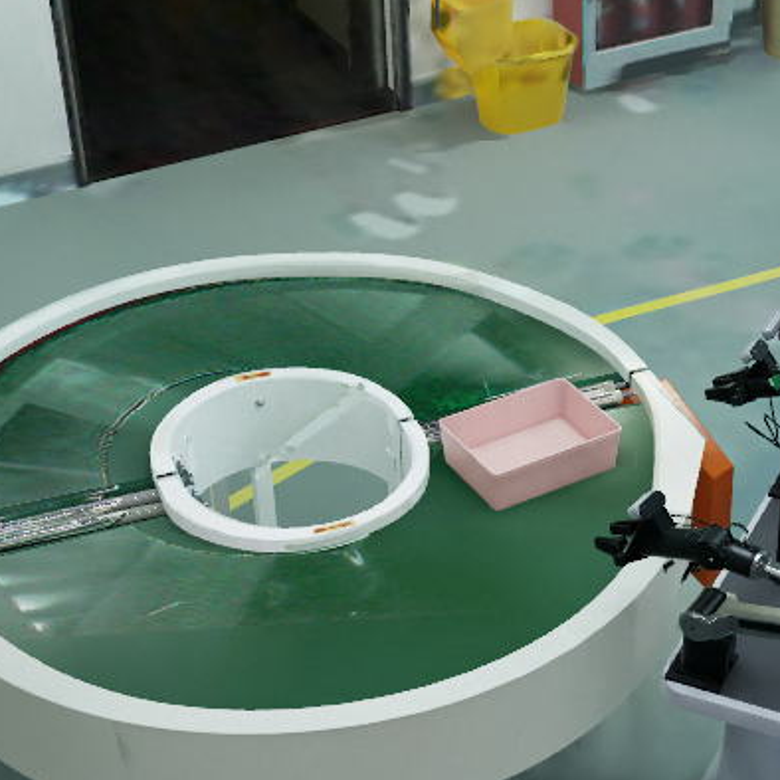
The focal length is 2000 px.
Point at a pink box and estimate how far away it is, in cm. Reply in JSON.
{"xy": [545, 446], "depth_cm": 419.4}
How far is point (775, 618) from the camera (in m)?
3.497
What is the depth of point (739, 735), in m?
3.876
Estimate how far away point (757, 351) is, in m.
3.969
